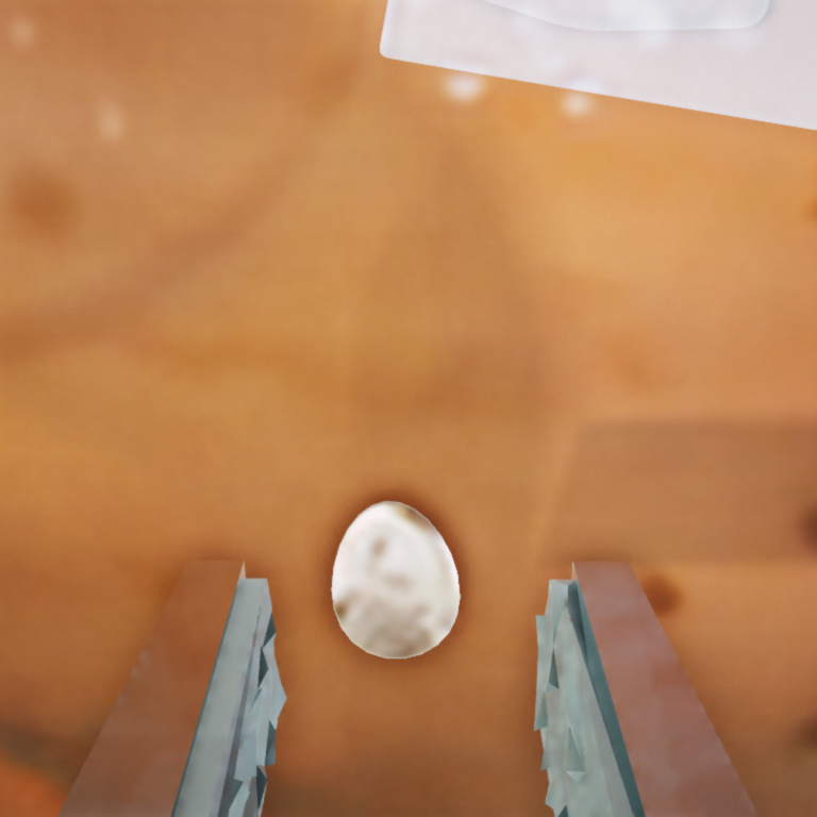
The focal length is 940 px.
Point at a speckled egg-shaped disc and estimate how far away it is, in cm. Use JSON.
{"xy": [379, 560], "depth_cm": 9.9}
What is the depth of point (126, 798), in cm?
5.3
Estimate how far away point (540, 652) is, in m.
0.074
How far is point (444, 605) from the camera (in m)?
0.101
